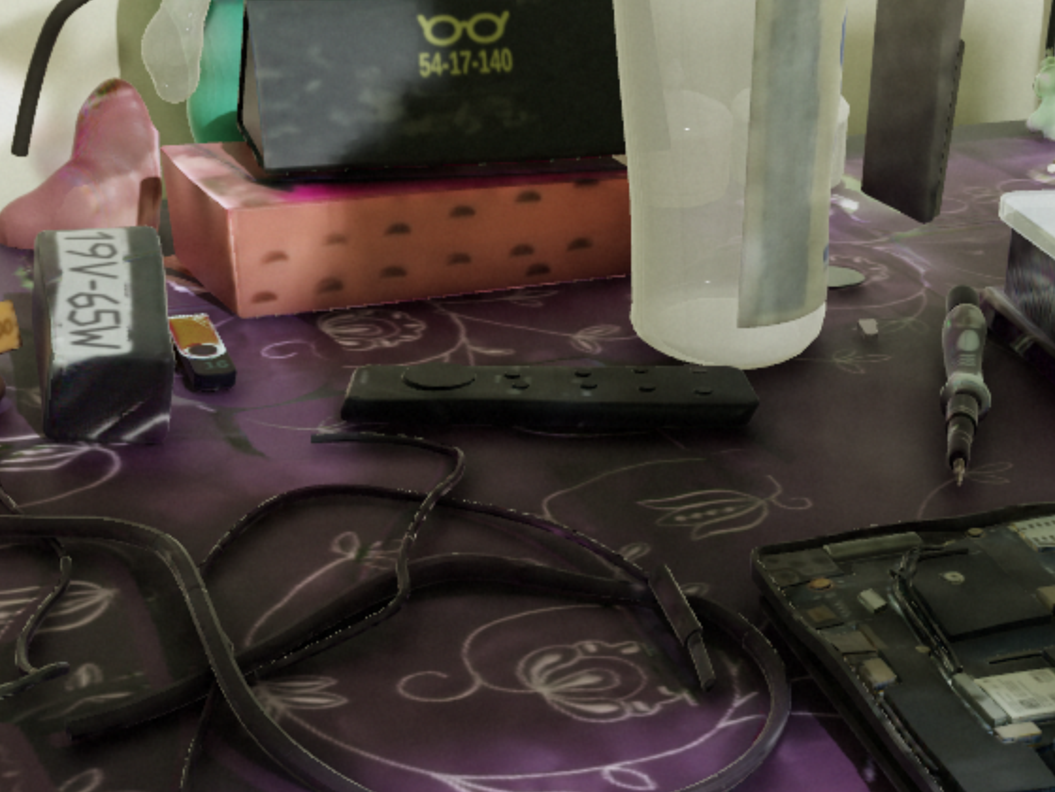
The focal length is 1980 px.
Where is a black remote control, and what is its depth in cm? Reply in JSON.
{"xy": [703, 385], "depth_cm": 67.4}
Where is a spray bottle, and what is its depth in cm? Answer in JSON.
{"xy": [752, 200], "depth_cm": 67.9}
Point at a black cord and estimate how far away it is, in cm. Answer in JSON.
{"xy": [64, 527], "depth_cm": 57.7}
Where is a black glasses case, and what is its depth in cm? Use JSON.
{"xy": [515, 74], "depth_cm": 78.6}
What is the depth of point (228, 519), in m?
0.600
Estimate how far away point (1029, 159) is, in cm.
96.7
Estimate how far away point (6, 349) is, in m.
0.669
